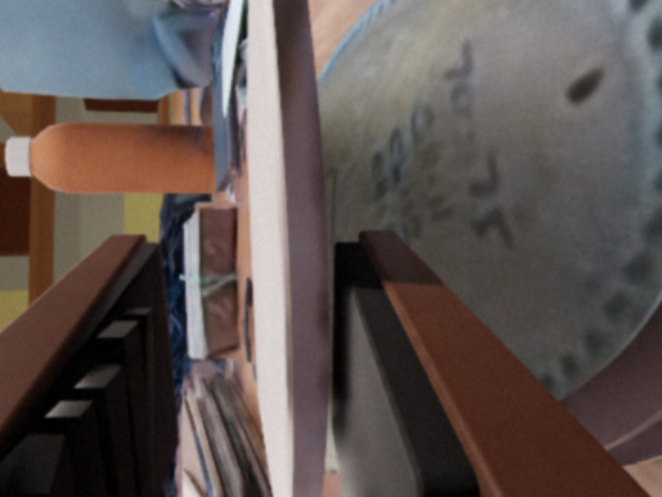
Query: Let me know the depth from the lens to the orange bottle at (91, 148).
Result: Depth: 48.8 centimeters.
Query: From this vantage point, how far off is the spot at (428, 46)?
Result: It's 14.2 centimeters away.
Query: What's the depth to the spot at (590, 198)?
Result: 9.8 centimeters or so.
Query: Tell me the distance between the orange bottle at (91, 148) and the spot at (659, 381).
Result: Around 50.8 centimeters.
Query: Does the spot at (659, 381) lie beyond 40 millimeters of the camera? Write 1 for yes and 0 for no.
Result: 1
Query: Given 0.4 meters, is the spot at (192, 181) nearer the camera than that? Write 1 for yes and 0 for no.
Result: 0
